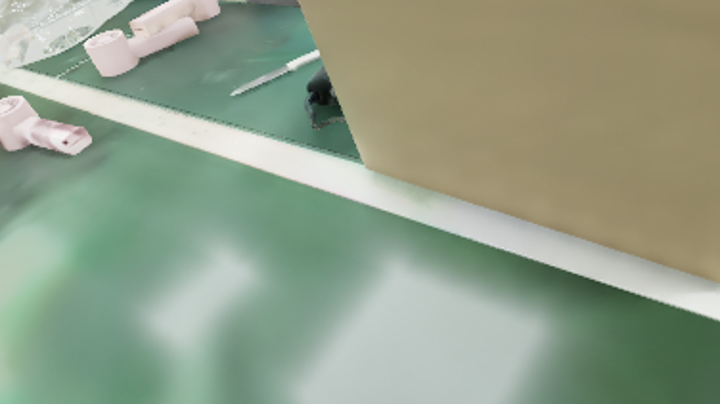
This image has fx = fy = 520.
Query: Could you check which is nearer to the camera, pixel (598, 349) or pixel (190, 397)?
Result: Looks like pixel (598, 349).
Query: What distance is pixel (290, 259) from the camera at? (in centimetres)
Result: It's about 45.1 cm away.
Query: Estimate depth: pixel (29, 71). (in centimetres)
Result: That's 98.6 cm.
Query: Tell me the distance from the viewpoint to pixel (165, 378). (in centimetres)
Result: That's 39.4 cm.
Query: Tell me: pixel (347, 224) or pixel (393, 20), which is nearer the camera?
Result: Pixel (393, 20) sits closer.
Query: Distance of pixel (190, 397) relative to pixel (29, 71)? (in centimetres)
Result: Approximately 84.7 cm.
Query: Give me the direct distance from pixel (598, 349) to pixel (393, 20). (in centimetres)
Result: Best guess: 25.1 cm.
